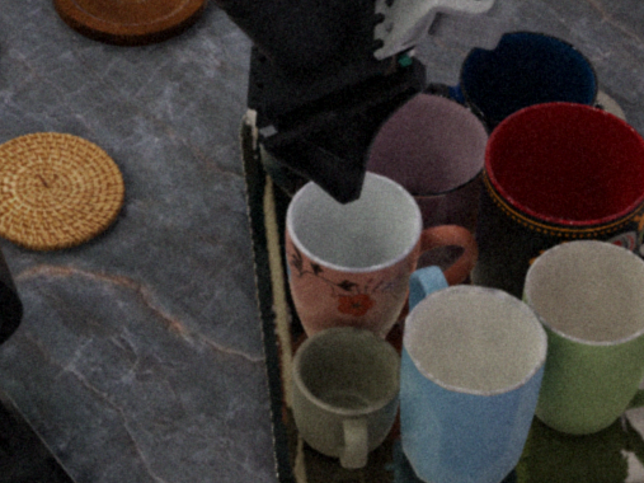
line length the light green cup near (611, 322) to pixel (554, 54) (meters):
0.2
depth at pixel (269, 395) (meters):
1.8
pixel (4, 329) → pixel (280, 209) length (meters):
0.3
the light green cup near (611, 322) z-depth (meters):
1.8
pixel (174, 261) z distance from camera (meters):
1.8
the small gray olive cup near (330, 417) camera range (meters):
1.7
